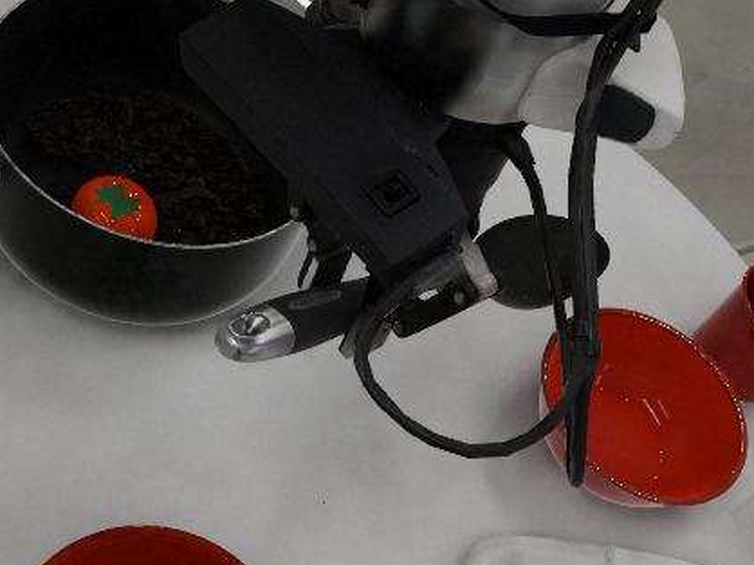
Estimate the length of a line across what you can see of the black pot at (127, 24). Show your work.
Actual size ~ 25.1 cm
Edge pixels: (0, 18), (241, 301)
Size in pixels = sqrt((241 - 0)**2 + (301 - 18)**2) = 372 px
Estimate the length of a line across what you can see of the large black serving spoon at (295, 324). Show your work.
Actual size ~ 2.9 cm
Edge pixels: (285, 294), (304, 349)
Size in pixels = sqrt((304 - 285)**2 + (349 - 294)**2) = 58 px
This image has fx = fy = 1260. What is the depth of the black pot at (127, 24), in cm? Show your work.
Distance = focal length * actual size / size in pixels = 1260 * 25.1 / 372 = 85.0 cm
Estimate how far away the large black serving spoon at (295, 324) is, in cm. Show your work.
Distance = focal length * actual size / size in pixels = 1260 * 2.9 / 58 = 63.0 cm
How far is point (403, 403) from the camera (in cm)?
89.6
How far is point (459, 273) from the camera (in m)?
0.552
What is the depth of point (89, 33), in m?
0.928
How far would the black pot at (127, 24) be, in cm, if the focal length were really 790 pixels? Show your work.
Distance = focal length * actual size / size in pixels = 790 * 25.1 / 372 = 53.3 cm
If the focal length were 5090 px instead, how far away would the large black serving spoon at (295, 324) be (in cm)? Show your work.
Distance = focal length * actual size / size in pixels = 5090 * 2.9 / 58 = 254.5 cm
